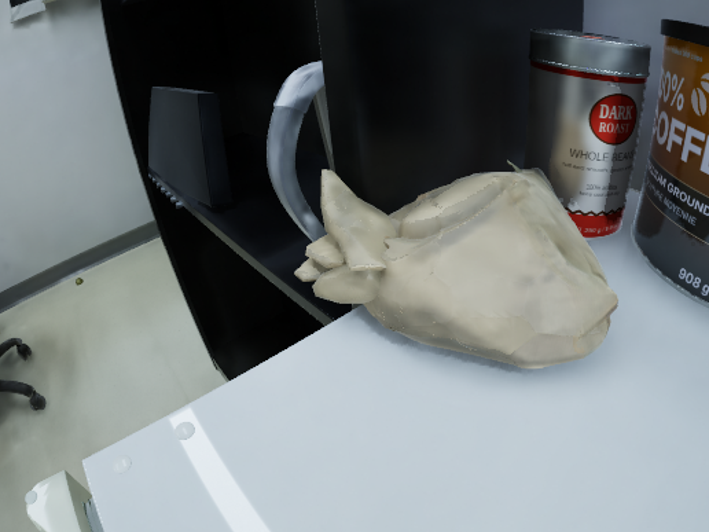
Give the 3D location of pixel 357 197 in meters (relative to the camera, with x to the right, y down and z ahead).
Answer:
(0.002, -0.040, 0.240)

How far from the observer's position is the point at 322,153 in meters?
0.820

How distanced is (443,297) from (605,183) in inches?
6.39

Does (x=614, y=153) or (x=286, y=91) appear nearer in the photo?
(x=614, y=153)

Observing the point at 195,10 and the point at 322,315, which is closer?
the point at 322,315

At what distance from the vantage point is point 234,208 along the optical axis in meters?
0.652

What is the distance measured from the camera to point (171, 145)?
765 mm

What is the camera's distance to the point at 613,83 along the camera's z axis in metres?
0.207

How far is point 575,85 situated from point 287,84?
0.205 metres

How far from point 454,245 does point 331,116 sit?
10.2 centimetres

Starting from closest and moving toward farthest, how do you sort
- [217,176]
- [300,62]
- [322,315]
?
[322,315]
[217,176]
[300,62]

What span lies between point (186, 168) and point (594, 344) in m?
0.711

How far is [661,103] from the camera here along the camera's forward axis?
0.208m

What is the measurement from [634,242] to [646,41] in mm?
221

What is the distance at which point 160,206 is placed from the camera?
101.1 centimetres

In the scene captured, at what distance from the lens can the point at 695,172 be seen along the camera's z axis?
0.600 feet

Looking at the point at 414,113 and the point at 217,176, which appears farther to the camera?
the point at 217,176

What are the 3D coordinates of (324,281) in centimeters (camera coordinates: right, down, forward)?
(-1.6, 0.8, 22.0)

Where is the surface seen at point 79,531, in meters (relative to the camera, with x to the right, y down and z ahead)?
(-0.120, 0.117, 0.129)

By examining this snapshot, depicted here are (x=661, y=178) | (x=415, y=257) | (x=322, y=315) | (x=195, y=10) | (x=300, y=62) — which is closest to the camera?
(x=415, y=257)

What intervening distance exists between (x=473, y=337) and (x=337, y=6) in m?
0.172

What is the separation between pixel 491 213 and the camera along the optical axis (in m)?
0.190

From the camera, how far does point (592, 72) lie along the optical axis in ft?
0.680
